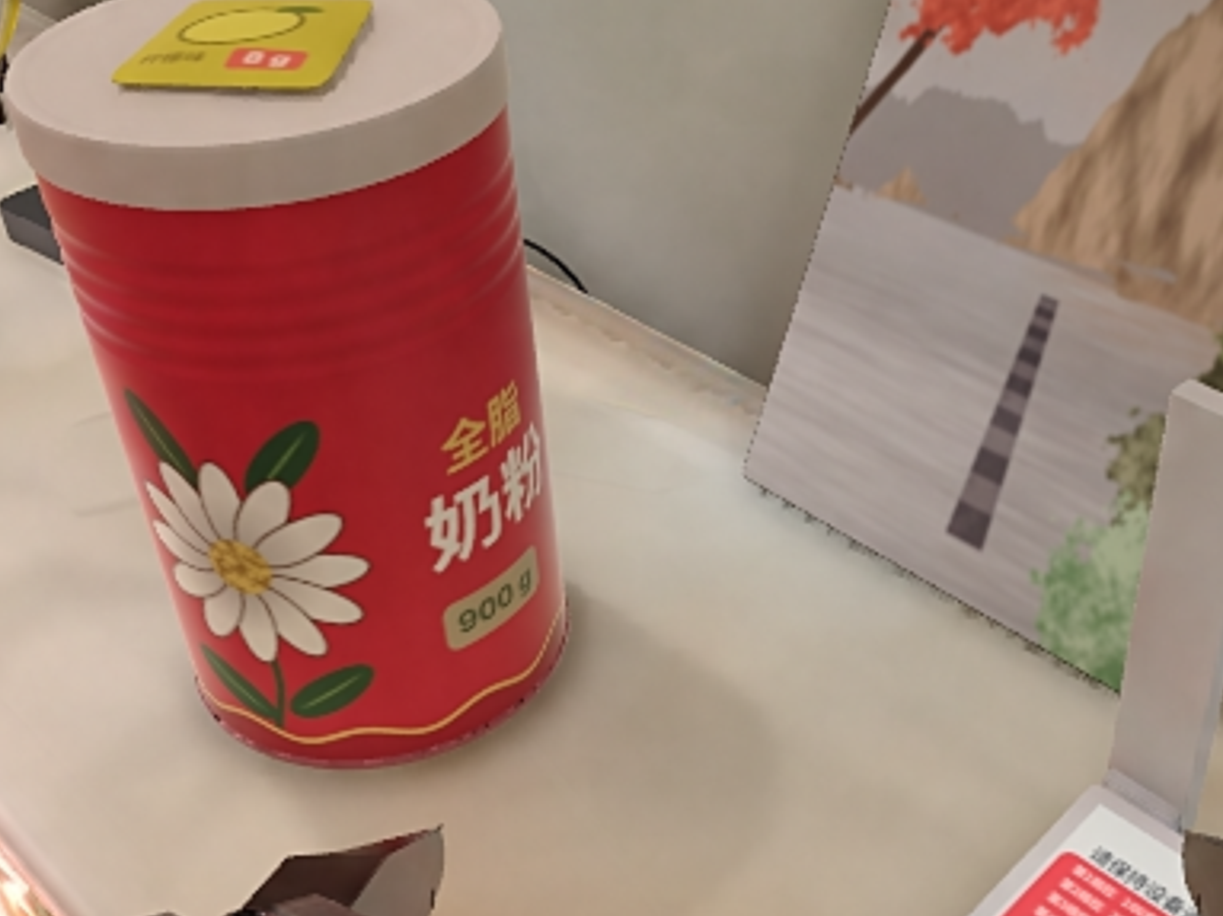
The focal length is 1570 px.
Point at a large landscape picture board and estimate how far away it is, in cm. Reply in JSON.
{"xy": [1080, 106], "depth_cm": 50.7}
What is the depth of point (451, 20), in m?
0.434
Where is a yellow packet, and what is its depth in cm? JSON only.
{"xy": [199, 49], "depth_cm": 40.8}
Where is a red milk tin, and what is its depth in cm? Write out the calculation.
Position in the image: (429, 582)
Endpoints: (134, 481), (542, 420)
Apparent span = √((542 - 134)² + (481 - 420)²) = 413 px
Physical span ≈ 12.0 cm
Distance from the camera = focal length × physical span / apparent span = 1570 × 12.0 / 413 = 45.6 cm
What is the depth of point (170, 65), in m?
0.403
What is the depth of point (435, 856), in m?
0.218
